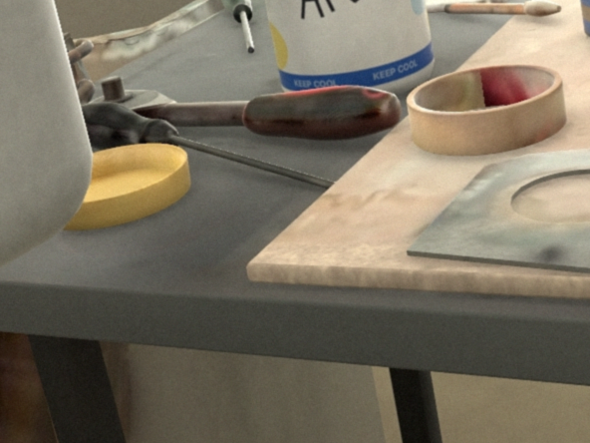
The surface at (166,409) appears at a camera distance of 1.19 meters.
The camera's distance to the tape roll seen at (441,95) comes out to 0.69 meters.
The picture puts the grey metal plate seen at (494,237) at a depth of 0.52 meters.
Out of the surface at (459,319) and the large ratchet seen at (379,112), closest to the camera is the surface at (459,319).
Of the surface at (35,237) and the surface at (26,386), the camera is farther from the surface at (26,386).
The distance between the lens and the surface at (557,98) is 0.63 meters.
